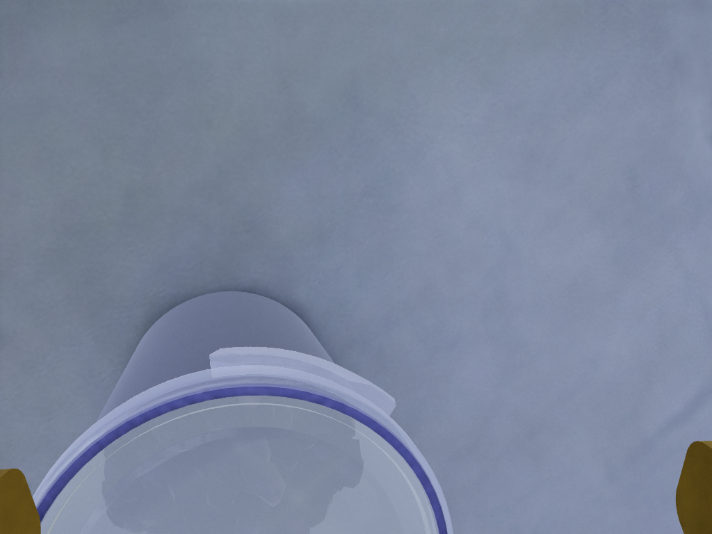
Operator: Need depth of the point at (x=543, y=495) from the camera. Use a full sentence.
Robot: The estimated depth of the point at (x=543, y=495) from the camera is 12.6 inches.
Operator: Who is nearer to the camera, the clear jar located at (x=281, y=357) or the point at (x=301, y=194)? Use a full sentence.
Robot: Comparing how far the clear jar located at (x=281, y=357) and the point at (x=301, y=194) are from the camera, the nearer is the clear jar located at (x=281, y=357).
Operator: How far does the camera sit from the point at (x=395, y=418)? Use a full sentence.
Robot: The point at (x=395, y=418) has a depth from the camera of 11.7 inches.
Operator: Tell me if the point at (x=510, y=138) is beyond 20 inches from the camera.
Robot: No.
